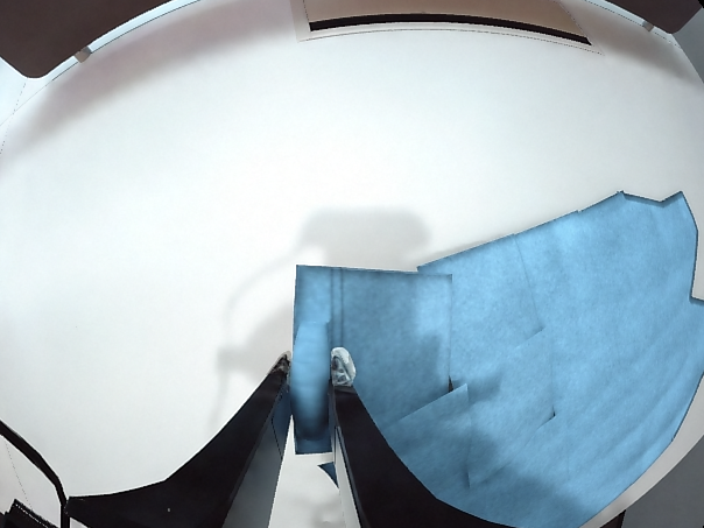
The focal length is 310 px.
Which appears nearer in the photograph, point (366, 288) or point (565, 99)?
point (366, 288)

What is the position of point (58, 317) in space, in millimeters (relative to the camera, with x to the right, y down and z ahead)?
(-278, 50, 191)

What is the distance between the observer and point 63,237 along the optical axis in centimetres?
20.3

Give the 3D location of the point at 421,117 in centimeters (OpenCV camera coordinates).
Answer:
(5.5, -11.5, 21.7)

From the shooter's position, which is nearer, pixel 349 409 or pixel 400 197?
pixel 349 409

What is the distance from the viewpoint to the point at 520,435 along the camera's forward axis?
0.166 metres

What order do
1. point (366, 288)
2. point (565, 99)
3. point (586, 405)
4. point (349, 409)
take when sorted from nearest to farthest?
1. point (349, 409)
2. point (366, 288)
3. point (586, 405)
4. point (565, 99)

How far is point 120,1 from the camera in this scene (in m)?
0.189

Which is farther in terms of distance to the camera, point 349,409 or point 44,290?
point 44,290

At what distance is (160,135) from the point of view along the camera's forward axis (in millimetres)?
216

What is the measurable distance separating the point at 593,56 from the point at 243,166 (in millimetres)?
439

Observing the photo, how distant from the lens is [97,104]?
22.5 cm

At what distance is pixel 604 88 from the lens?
23.1 centimetres

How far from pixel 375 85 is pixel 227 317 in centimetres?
21.2

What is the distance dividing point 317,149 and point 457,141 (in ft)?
0.351

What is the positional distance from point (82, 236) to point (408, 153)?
0.966ft

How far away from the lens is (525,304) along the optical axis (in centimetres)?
17.7

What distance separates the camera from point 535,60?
0.232 meters

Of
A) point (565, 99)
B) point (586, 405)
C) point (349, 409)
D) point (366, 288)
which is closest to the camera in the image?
point (349, 409)

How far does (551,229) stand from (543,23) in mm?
292

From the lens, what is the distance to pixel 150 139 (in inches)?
8.48

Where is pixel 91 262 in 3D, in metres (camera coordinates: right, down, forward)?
(-0.228, -0.002, 0.199)

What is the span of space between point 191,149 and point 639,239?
0.409 m
